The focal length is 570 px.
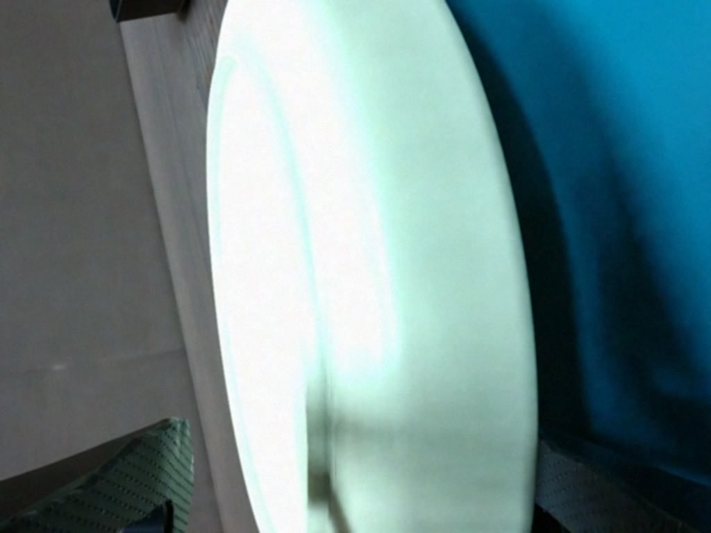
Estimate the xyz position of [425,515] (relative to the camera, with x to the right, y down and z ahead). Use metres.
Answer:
(0.010, 0.035, 0.080)

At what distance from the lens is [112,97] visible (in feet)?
2.09

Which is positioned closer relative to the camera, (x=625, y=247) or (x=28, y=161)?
(x=625, y=247)

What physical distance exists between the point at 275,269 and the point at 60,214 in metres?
0.53

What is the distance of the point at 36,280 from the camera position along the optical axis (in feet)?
1.78

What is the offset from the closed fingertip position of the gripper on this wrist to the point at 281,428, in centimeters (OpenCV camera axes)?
(-1.7, 0.8, 4.3)

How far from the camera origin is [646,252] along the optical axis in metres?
0.09

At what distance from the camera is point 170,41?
0.45 m

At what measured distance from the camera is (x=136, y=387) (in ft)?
1.78

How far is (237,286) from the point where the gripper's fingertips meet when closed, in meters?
0.10

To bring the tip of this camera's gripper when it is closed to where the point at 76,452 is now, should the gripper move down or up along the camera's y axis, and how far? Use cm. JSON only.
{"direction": "down", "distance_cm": 13.3}

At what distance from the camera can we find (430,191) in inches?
3.04

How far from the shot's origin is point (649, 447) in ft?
0.29

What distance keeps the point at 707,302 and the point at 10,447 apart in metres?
0.56

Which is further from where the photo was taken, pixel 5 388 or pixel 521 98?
pixel 5 388

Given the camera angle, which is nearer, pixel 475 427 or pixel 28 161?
pixel 475 427

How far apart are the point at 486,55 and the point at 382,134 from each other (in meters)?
0.04

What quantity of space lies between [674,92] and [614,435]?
55 mm

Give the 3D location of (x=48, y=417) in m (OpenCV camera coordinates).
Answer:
(-0.272, 0.134, 0.507)

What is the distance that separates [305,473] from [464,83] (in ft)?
0.27

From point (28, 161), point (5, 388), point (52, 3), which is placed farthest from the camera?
point (52, 3)

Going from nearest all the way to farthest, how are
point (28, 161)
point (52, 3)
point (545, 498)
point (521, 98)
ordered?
point (545, 498) < point (521, 98) < point (28, 161) < point (52, 3)

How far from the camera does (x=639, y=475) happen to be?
0.06m

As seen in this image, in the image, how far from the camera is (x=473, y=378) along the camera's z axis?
76mm

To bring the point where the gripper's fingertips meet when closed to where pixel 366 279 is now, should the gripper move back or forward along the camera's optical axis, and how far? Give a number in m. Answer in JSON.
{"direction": "back", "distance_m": 0.020}

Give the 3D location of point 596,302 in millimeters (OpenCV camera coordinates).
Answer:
(40, 6, 95)

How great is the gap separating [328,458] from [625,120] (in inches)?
2.79
